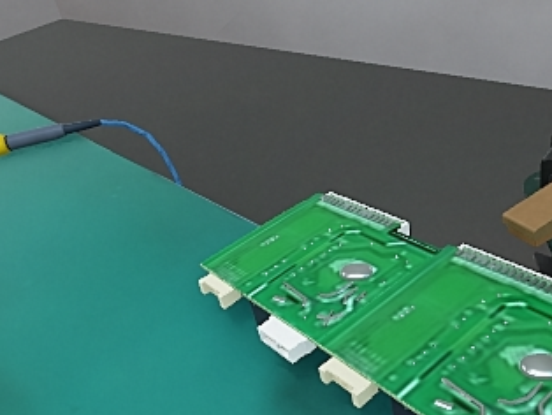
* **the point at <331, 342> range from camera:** 0.172 m
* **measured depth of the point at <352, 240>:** 0.217 m
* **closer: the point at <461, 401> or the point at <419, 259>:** the point at <461, 401>
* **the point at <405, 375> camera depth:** 0.154 m
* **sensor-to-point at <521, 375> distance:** 0.146 m
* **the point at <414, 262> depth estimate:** 0.197 m
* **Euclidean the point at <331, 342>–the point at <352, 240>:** 0.054 m
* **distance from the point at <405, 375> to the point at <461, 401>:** 0.017 m
